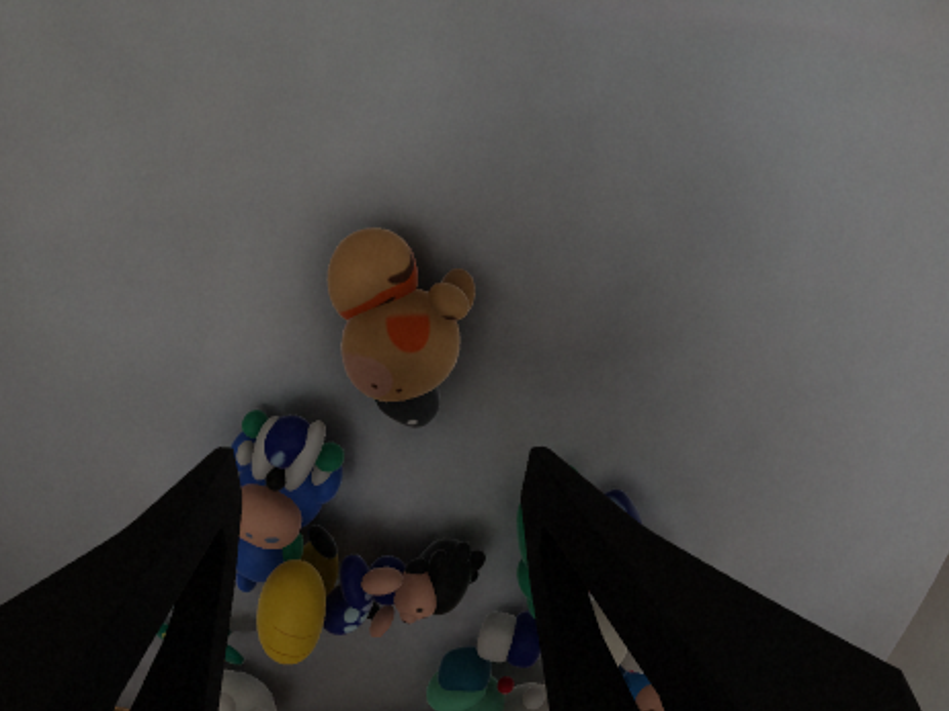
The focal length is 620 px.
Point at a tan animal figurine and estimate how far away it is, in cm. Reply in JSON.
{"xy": [417, 324], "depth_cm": 15.8}
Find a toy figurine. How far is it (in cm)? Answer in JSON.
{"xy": [419, 584], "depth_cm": 18.8}
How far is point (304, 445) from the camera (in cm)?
17.6
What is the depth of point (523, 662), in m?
0.208
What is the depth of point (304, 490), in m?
0.186
